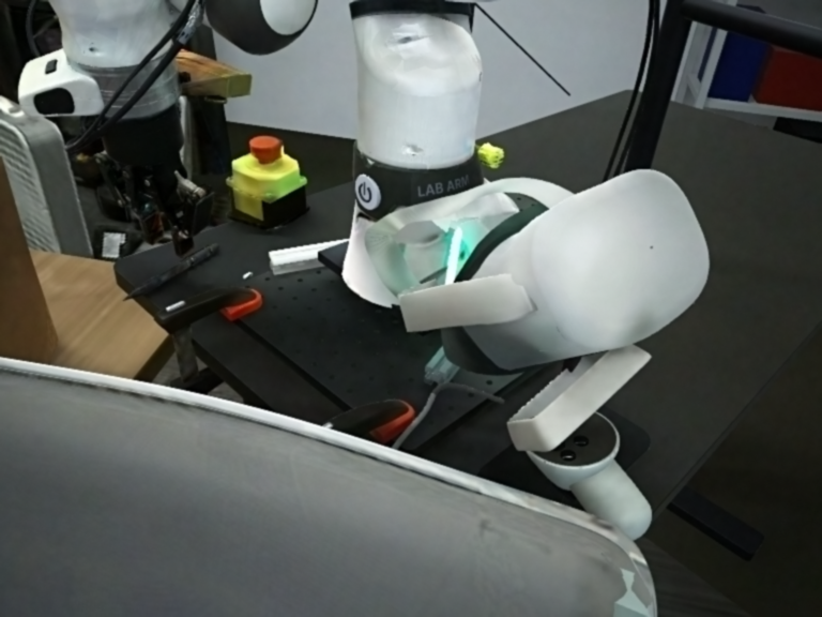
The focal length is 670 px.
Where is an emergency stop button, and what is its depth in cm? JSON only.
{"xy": [260, 178], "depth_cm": 81.7}
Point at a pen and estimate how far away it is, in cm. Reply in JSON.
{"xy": [182, 266], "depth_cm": 75.5}
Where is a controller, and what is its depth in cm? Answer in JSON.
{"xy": [590, 467], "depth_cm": 44.6}
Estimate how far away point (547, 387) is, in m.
0.501
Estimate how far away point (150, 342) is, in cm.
90.0
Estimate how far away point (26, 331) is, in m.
0.778
